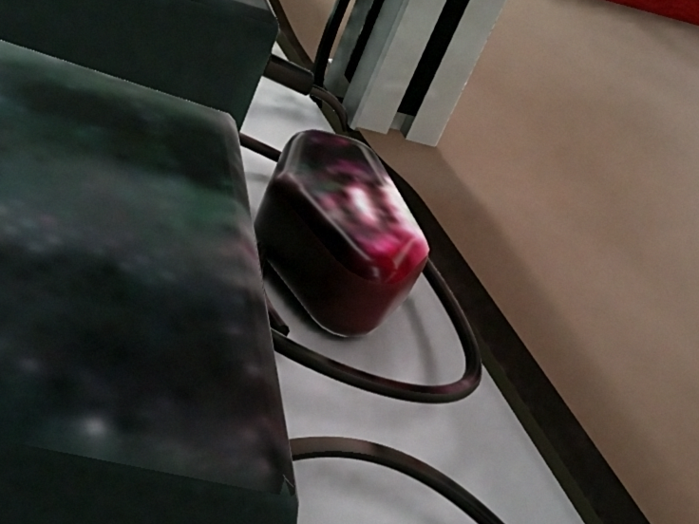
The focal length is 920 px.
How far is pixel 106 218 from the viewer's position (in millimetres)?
160

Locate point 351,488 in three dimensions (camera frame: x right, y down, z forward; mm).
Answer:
(1, 53, 213)

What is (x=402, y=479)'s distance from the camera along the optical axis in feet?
0.726

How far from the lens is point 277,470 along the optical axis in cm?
12.8

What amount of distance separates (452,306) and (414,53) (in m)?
0.132

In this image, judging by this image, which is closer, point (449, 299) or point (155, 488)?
point (155, 488)

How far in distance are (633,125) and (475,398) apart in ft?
1.005

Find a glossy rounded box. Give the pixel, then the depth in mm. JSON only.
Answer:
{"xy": [324, 226], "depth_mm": 249}

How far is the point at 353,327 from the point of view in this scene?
24.9cm

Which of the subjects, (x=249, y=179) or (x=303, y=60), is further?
(x=303, y=60)

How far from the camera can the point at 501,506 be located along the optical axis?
0.743ft

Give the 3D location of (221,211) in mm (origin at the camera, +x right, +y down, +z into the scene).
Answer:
(-24, -10, 176)

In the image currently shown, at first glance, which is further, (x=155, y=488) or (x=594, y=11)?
(x=594, y=11)

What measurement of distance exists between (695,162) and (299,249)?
1.063ft

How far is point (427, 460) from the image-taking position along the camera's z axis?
0.755 feet

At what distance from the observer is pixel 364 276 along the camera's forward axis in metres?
0.240

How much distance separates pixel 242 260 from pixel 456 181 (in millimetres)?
205

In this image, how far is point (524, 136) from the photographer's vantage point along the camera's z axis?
436 millimetres
